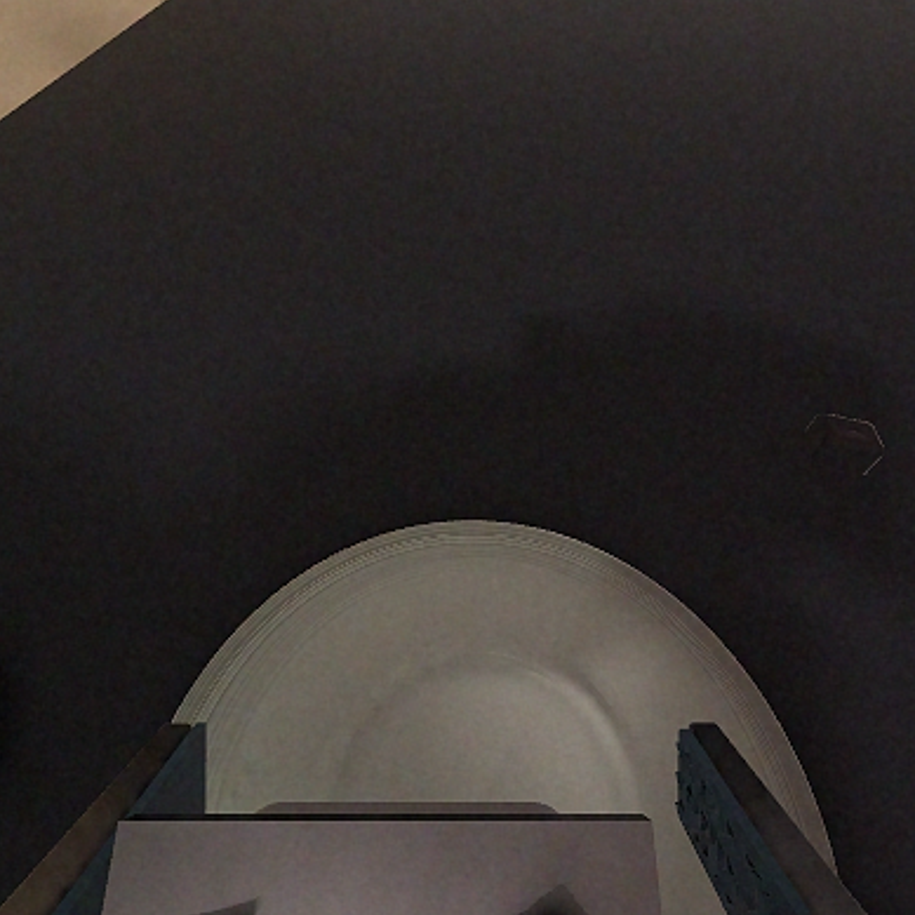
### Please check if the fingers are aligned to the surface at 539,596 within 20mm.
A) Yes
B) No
B)

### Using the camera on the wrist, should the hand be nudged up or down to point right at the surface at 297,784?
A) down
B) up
A)

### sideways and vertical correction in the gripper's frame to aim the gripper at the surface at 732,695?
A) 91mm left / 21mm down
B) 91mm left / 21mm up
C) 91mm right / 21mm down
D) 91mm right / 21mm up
C)

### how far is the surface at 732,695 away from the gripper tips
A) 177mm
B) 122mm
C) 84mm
B)

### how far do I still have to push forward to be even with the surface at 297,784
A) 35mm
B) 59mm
A)

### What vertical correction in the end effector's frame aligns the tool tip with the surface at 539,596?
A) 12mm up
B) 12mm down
A)

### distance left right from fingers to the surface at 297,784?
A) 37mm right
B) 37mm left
B)

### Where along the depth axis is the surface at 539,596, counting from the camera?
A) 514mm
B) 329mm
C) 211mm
C)

